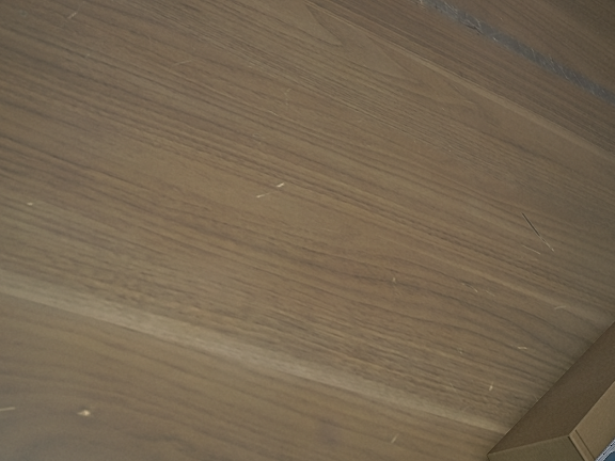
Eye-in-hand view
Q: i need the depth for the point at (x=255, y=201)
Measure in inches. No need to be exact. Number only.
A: 16
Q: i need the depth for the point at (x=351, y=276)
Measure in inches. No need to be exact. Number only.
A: 16
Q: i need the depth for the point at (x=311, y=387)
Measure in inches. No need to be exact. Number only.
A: 15
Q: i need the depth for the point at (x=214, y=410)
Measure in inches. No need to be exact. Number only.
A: 13
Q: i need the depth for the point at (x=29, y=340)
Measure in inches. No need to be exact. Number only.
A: 12
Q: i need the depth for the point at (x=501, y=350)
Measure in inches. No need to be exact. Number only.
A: 18
